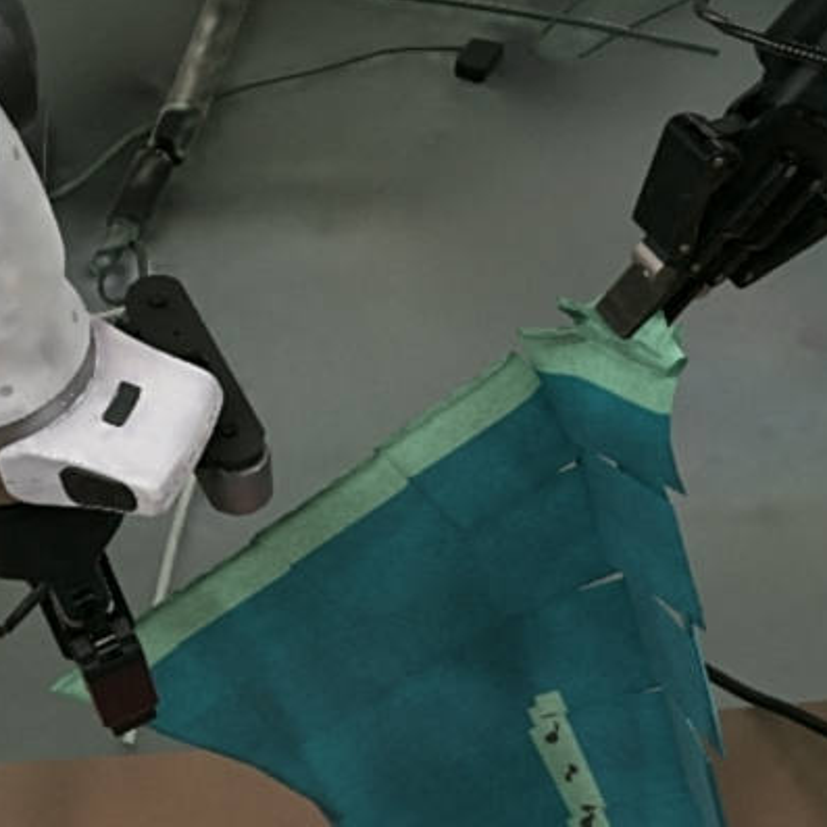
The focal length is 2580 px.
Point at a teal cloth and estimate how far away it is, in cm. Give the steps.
Location: (461, 698)
Opposite edges: (154, 604), (686, 558)
Apparent size = √((686 − 154)² + (604 − 558)²) = 534 px
Physical size ≈ 24.6 cm
Depth = focal length × physical size / apparent size = 2580 × 24.6 / 534 = 118.9 cm
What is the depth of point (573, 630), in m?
1.285
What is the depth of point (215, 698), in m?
1.241
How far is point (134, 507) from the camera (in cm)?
101.8
